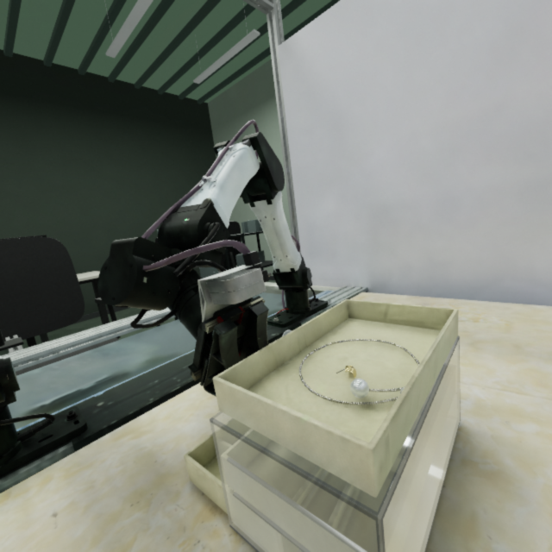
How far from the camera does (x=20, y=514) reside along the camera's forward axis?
278mm

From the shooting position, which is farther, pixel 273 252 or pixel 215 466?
pixel 273 252

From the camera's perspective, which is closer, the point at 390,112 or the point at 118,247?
the point at 118,247

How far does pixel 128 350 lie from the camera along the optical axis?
0.78m

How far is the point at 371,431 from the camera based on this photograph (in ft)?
0.60

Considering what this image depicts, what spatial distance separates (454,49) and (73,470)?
107.3 centimetres

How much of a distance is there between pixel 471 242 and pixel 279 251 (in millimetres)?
512

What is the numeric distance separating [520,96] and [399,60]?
309 mm

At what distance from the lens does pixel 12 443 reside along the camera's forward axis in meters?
0.35

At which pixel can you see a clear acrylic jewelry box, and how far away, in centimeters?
[260, 473], 19.2 centimeters

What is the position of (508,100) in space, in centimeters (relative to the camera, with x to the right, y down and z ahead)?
(52.1, -39.4, 63.0)

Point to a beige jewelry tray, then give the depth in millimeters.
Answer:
(362, 429), 186 millimeters

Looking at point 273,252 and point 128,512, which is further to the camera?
point 273,252

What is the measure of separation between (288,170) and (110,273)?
942mm

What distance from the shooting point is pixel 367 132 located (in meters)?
0.85

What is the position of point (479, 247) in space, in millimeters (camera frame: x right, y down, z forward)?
(525, -75, 726)

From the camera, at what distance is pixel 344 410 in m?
0.21

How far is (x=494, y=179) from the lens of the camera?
676mm

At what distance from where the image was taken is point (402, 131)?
0.79 m
